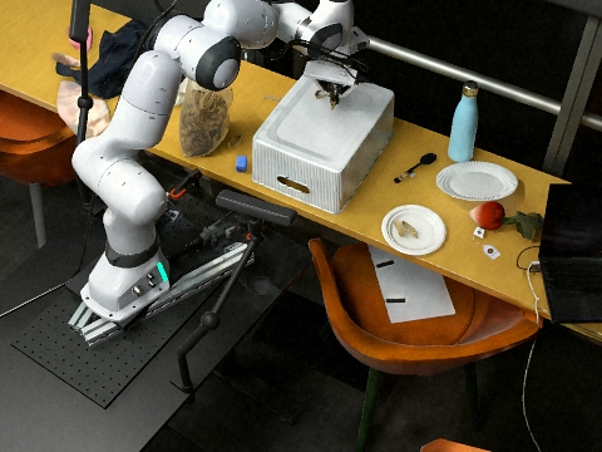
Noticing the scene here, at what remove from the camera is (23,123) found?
9.818ft

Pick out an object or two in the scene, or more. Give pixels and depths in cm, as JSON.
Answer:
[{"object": "white plate", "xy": [494, 176], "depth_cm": 245.5}, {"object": "light blue bottle", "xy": [463, 153], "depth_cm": 247.2}, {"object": "chair", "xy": [472, 325], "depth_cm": 249.1}, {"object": "black laptop", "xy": [570, 266], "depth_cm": 225.1}, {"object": "white storage box", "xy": [330, 138], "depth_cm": 235.2}]

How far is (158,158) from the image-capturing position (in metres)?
3.540

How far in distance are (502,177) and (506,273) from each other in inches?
12.47

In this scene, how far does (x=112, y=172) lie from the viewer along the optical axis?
1871 millimetres

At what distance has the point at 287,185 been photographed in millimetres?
2454

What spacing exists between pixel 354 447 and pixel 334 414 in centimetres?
12.9

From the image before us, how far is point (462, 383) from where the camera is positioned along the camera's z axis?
9.488ft

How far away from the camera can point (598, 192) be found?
2.193m

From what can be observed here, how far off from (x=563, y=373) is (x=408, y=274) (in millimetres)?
742

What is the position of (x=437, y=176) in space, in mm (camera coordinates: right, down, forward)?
(383, -140, 2448)

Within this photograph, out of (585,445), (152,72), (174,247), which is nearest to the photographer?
(152,72)

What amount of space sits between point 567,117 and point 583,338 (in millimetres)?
961

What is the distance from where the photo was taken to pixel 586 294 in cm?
219.5

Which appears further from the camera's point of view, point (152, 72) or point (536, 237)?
point (536, 237)

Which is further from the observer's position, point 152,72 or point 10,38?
point 10,38

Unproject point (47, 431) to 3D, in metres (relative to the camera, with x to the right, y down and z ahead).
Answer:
(-0.568, 0.459, 1.985)

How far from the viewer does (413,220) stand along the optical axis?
93.30 inches
